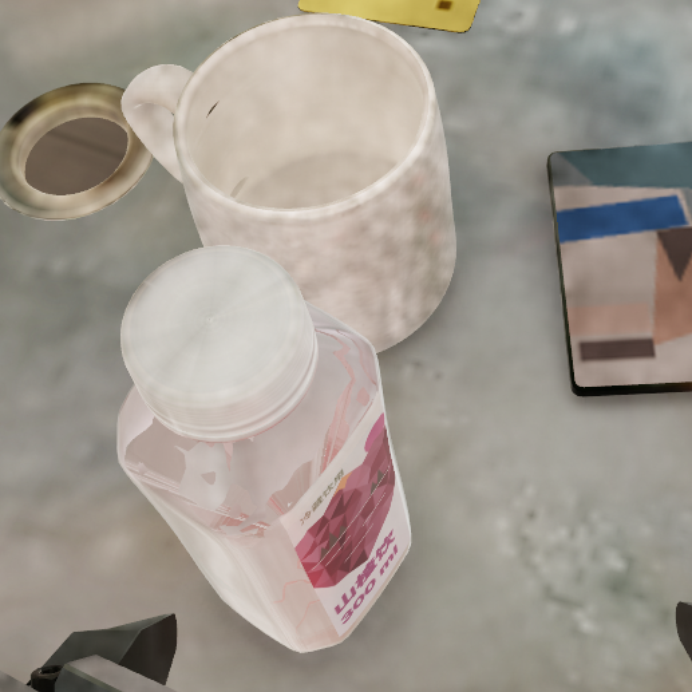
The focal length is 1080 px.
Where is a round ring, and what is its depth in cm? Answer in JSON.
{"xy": [76, 206], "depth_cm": 46.1}
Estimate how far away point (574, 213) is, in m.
0.42
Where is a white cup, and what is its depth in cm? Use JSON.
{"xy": [299, 149], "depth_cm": 43.0}
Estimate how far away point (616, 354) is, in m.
0.39
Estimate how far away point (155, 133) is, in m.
0.41
